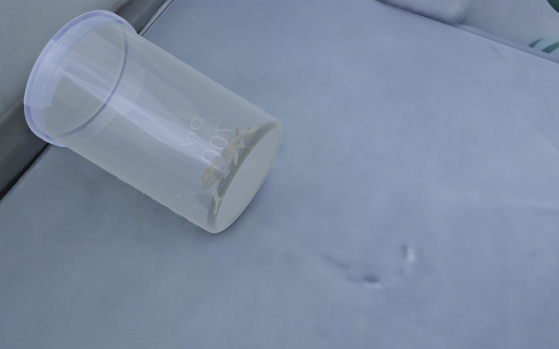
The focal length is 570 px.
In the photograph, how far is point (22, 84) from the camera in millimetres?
400

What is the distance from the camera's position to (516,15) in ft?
2.404

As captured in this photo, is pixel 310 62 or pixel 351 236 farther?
pixel 310 62

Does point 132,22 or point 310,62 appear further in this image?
point 310,62

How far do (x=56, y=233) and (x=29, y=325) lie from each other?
65mm

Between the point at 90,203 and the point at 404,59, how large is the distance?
0.363 m

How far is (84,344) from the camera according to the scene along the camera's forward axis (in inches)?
12.20

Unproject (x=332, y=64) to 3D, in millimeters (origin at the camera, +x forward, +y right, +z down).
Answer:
(560, 53, -109)

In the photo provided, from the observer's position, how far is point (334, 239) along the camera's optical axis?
399 millimetres

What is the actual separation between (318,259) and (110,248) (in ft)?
0.446

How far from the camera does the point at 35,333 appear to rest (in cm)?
30.9

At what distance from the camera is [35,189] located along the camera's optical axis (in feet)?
1.243

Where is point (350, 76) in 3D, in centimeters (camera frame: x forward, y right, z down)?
(55.1, 6.9, -9.6)

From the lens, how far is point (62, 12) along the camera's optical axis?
42.4 cm

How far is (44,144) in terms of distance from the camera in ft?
1.350

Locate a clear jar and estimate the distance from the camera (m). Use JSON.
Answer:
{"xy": [214, 142], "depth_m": 0.329}

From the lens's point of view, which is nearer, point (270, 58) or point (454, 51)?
point (270, 58)

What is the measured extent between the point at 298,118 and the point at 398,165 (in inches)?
3.72
